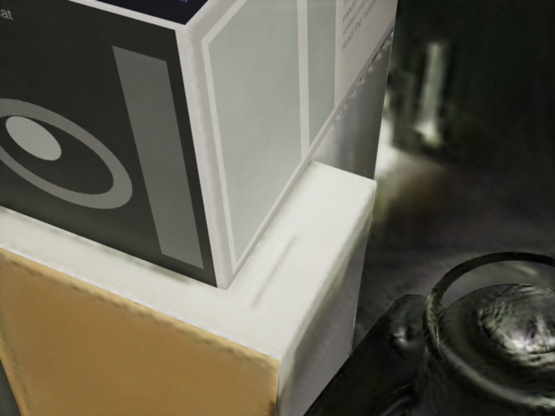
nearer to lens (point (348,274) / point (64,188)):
point (64,188)
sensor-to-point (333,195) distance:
29.7cm
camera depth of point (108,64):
20.6cm
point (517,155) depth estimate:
27.4cm
